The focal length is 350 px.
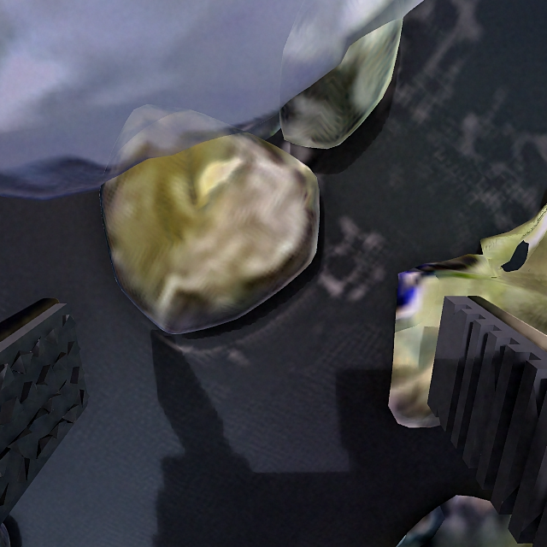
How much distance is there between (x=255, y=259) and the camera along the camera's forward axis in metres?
0.084

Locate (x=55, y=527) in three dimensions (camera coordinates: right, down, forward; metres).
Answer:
(-0.074, 0.086, 0.120)

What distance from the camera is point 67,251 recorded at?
0.091m

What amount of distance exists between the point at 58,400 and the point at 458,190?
0.322 ft

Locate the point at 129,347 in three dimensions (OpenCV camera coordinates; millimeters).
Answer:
(-41, 21, 100)

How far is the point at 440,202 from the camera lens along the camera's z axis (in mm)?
90

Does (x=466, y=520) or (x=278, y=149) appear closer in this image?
(x=278, y=149)

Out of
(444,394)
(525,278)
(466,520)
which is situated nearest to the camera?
(444,394)

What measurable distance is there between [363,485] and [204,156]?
11.5 centimetres

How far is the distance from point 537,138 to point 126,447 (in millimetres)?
143

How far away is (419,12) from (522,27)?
0.024 metres

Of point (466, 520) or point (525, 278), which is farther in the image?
point (466, 520)

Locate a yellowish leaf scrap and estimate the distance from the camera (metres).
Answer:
(162, 214), 0.080 metres

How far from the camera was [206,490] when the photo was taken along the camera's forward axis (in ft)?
0.386

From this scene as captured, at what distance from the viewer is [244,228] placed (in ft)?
0.266

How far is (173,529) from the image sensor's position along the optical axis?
0.123m

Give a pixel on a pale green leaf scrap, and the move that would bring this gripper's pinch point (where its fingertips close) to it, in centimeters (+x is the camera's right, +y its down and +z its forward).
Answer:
(342,93), offset (1.6, -5.2, 0.3)

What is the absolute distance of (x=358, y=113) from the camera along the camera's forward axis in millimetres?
74

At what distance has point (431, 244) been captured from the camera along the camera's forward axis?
94mm
